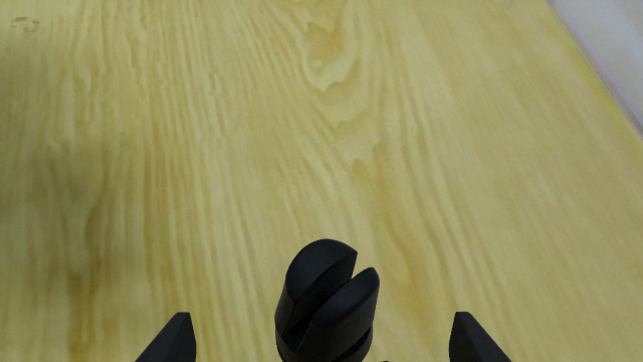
Of the point at (309, 28) and the black tabletop tripod at (316, 290), nearest the camera position is the black tabletop tripod at (316, 290).
The z-distance from the camera to the point at (523, 303) is 320mm.
Relative to the camera, the point at (631, 267) sits at a depth of 331mm.
The additional distance from the camera to the point at (369, 4), beyond the point at (370, 328), is 334mm.
In this image, the depth of the point at (514, 330) is roughly 311mm.
The point at (530, 122) is at a depth of 394mm.
Straight-line distance, the black tabletop tripod at (316, 290) to the point at (530, 122): 317mm.
